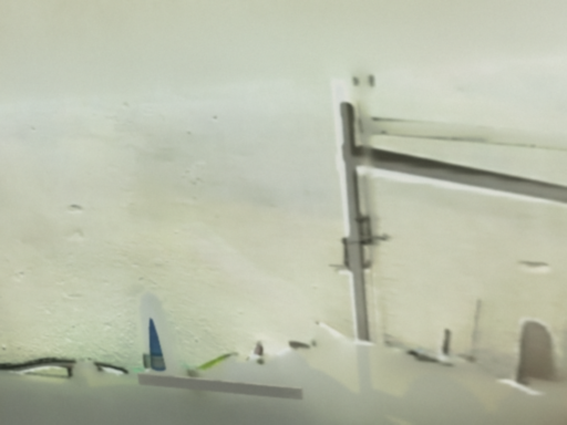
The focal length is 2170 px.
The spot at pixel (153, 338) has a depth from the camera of 3.29 m.
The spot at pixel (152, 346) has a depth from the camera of 3.29 m.
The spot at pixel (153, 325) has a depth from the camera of 3.28 m.
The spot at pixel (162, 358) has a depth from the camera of 3.30 m.
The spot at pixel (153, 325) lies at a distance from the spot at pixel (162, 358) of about 0.06 m.
